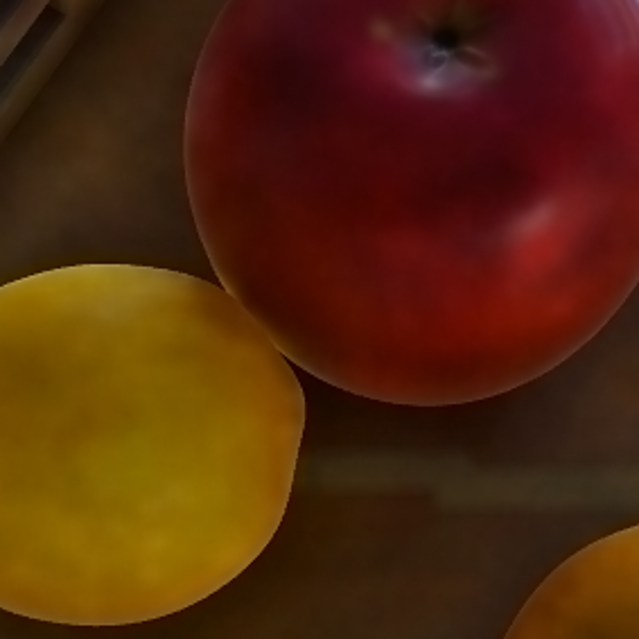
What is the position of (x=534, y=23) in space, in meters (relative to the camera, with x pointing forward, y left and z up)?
(0.592, -0.031, 0.043)

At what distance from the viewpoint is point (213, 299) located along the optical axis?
1.979ft

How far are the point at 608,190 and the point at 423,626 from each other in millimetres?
79

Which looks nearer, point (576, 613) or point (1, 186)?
point (576, 613)

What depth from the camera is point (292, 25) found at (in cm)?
59.3

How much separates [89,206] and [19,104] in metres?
0.021

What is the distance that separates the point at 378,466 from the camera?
0.636 metres

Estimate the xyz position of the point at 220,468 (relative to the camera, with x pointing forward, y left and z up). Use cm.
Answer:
(59.1, 1.5, -2.2)

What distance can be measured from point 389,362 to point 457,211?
0.103ft

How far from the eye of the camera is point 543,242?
587 millimetres

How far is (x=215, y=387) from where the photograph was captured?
0.591m

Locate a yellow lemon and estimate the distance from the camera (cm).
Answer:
(111, 380), 58.5 cm

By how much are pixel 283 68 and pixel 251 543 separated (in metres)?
0.071

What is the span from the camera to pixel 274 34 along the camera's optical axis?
23.36 inches

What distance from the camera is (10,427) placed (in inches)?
23.00

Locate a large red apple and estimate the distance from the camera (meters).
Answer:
[493, 77], 0.588 meters

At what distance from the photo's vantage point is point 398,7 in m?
0.594
